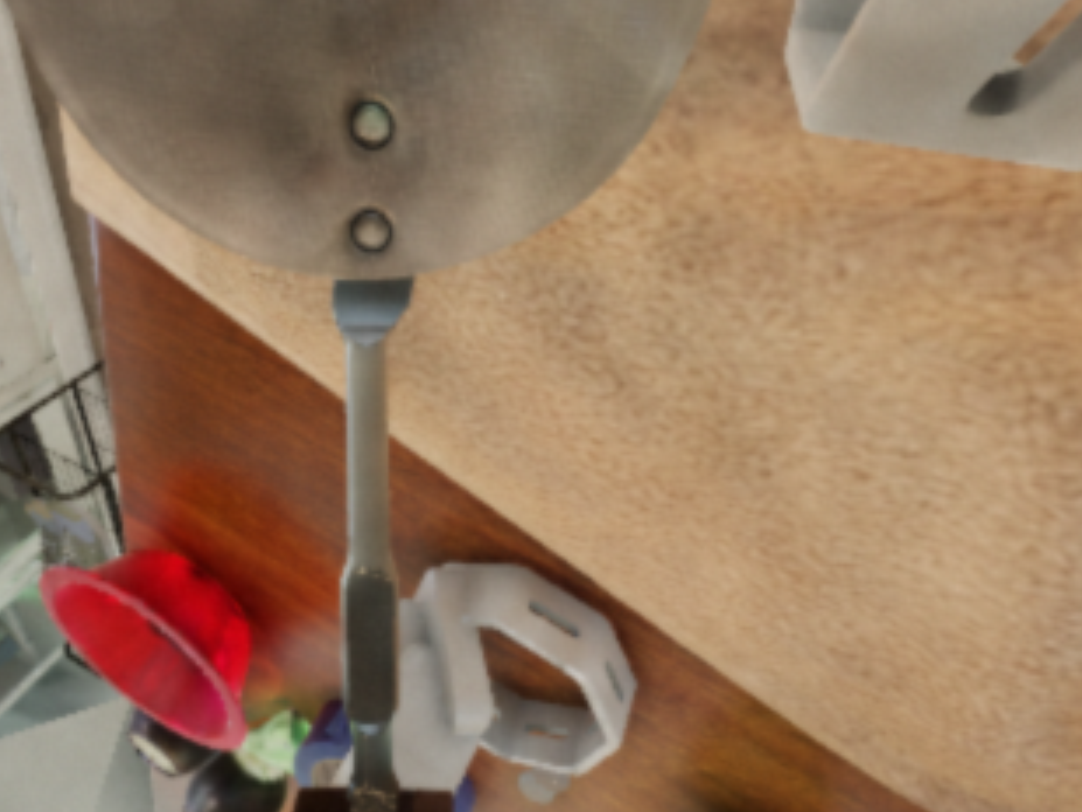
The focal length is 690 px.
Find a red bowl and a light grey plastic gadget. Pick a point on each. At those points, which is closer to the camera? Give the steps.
Red bowl: at (131, 614), depth ≈ 44.6 cm
Light grey plastic gadget: at (446, 722), depth ≈ 24.3 cm
Comparison: 24.3 < 44.6
Answer: light grey plastic gadget
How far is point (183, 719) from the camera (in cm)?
42.6
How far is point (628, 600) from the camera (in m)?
0.250
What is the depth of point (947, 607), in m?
0.189
